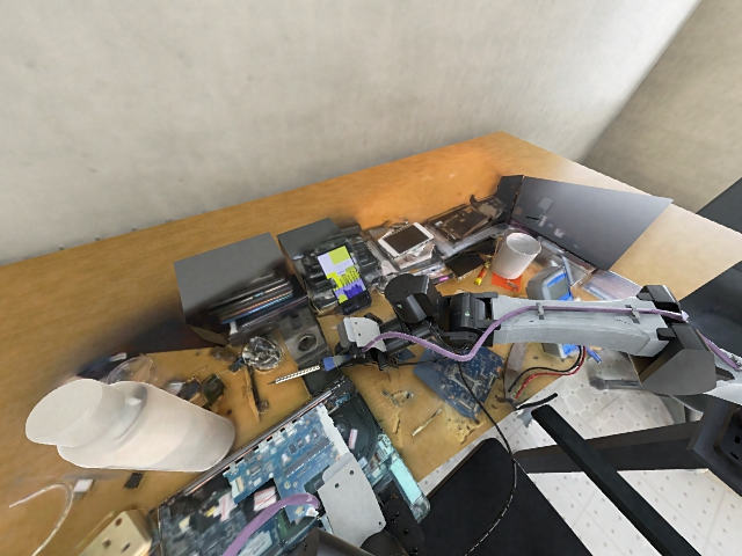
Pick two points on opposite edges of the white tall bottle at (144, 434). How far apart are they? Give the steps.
Physical size ~ 9.9 cm
Endpoints: (143, 470), (147, 383)
Size in the image = sqrt((147 - 143)**2 + (470 - 383)**2) = 87 px
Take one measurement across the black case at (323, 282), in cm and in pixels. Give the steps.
Physical size ~ 6.9 cm
Endpoints: (307, 291), (333, 278)
Size in the image = sqrt((333 - 307)**2 + (291 - 278)**2) = 29 px
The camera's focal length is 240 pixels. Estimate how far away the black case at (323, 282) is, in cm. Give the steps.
Depth = focal length * physical size / size in the image = 240 * 6.9 / 29 = 57.1 cm
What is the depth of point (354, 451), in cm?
39.2
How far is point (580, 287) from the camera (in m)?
0.657
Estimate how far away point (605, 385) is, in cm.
116.9
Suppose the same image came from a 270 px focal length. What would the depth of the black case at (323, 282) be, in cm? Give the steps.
Depth = focal length * physical size / size in the image = 270 * 6.9 / 29 = 64.2 cm
